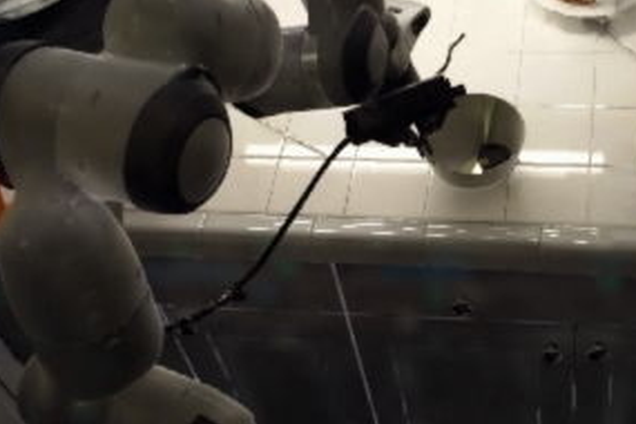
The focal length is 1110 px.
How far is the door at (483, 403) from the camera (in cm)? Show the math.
Physical size: about 33.9 cm
Opposite edges: (370, 398), (571, 408)
Size in pixels = sqrt((571 - 370)^2 + (408 - 398)^2) = 201 px
Distance = focal length * physical size / size in pixels = 1110 * 33.9 / 201 = 187.2 cm
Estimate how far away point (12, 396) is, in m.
1.926
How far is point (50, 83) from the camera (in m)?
0.854
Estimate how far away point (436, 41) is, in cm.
171.6
